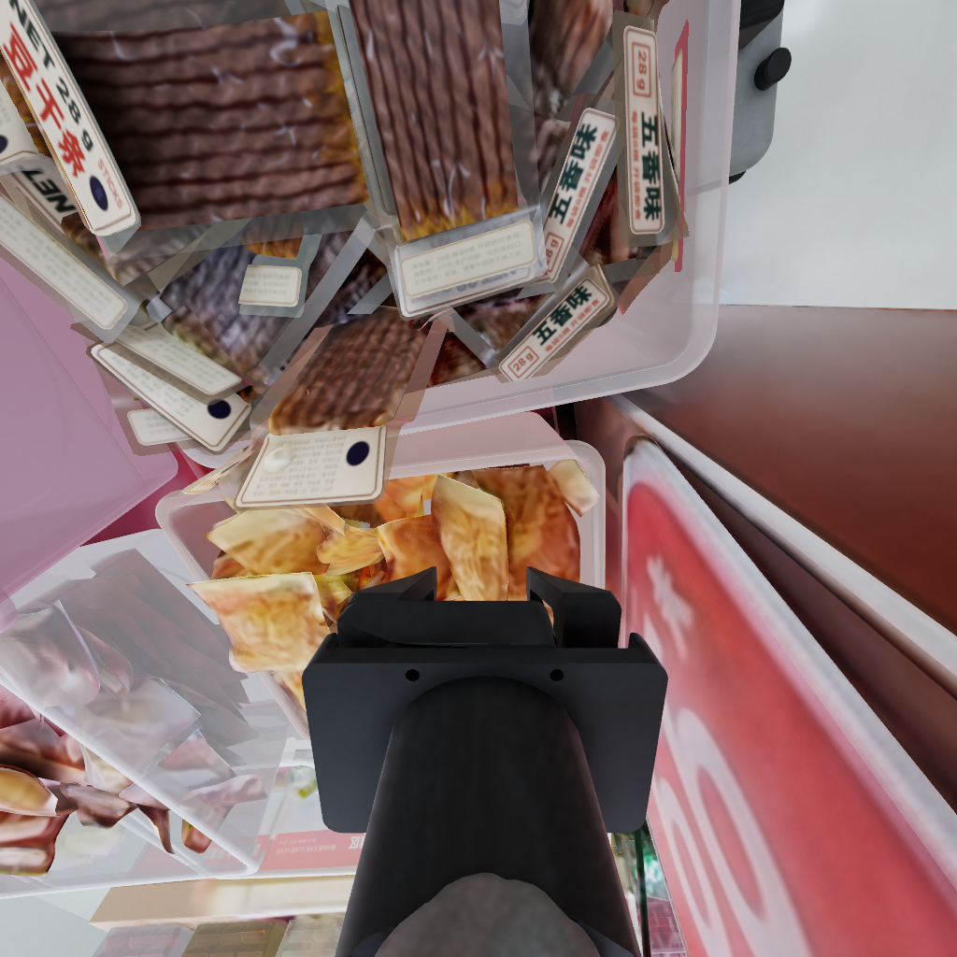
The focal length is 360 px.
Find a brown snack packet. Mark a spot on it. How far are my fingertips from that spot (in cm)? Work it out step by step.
Where the fingertips would meet: at (481, 577), depth ~ 20.4 cm
Brown snack packet: at (421, 69), depth ~ 13.0 cm
Forward = object depth - fingertip depth = 13.0 - 20.4 = -7.4 cm
Right of the fingertips ~ -2.3 cm
Down from the fingertips ~ -20.6 cm
Total distance = sqrt(forward**2 + right**2 + down**2) = sqrt((-7.4)**2 + (-2.3)**2 + (-20.6)**2) = 22.0 cm
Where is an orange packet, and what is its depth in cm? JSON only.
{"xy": [467, 544], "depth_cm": 23.1}
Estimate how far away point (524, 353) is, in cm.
19.0
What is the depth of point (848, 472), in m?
0.120
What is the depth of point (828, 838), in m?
0.094
